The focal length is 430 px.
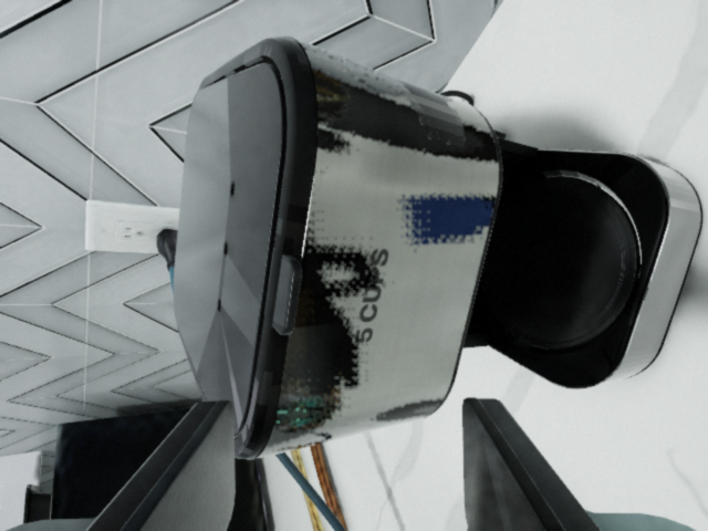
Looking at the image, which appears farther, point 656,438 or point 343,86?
point 656,438

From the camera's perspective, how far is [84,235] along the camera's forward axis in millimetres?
463

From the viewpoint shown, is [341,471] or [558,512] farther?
[341,471]

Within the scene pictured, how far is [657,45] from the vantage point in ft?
0.888

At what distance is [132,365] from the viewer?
73.0cm

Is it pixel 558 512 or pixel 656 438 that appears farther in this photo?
pixel 656 438

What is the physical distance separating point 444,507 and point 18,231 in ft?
1.634

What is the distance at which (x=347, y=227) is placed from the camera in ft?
0.407

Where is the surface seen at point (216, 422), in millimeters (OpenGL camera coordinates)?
(-21, -24, -68)

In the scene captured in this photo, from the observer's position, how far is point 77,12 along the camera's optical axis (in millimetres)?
297

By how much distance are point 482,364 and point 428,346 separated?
24.6 centimetres

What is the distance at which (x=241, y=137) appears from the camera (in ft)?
0.488

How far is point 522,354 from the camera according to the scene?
11.43 inches

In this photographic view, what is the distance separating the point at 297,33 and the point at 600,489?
40.1 cm

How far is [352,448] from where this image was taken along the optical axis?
22.06 inches

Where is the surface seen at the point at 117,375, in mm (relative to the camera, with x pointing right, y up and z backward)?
(-405, -189, -745)

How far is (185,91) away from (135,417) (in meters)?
0.641
